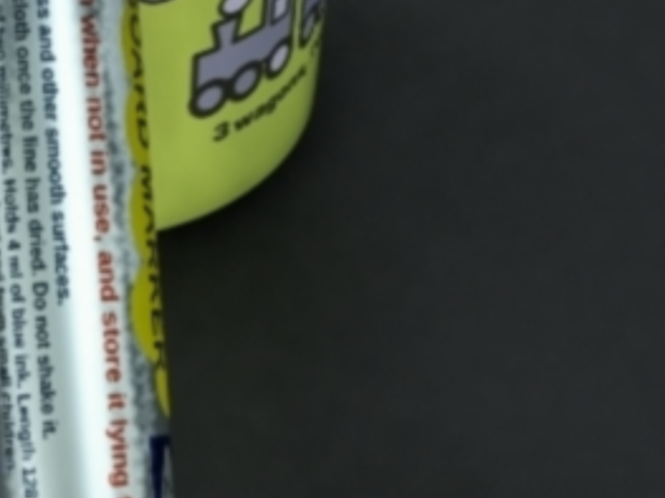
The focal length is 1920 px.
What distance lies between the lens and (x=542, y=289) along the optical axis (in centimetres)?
31.6

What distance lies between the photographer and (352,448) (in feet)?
0.95

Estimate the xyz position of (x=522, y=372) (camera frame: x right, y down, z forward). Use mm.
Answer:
(30, 20, 303)

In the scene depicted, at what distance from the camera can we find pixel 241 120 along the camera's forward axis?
0.31m

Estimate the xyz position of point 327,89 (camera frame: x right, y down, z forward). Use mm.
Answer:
(-1, -29, 345)

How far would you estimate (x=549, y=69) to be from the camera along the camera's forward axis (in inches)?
13.91

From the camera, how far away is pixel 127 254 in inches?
6.96

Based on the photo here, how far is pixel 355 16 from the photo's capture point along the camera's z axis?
0.36 metres

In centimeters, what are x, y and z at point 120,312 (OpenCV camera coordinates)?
(-2.0, 0.6, 17.5)

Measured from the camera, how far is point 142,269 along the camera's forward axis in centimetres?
17.8

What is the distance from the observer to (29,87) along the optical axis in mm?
175

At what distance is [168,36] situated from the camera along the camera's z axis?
0.28 meters
